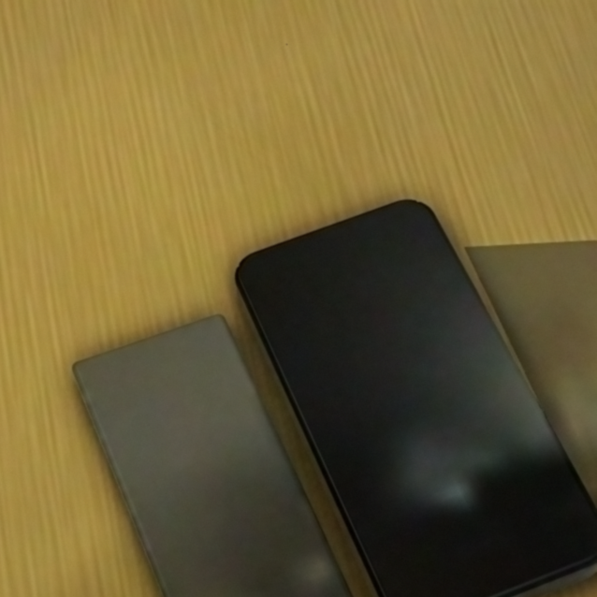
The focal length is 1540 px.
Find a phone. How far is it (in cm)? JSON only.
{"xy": [394, 371], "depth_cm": 40.5}
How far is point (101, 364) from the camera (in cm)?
41.4
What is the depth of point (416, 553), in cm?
38.1
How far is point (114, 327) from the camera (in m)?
0.430
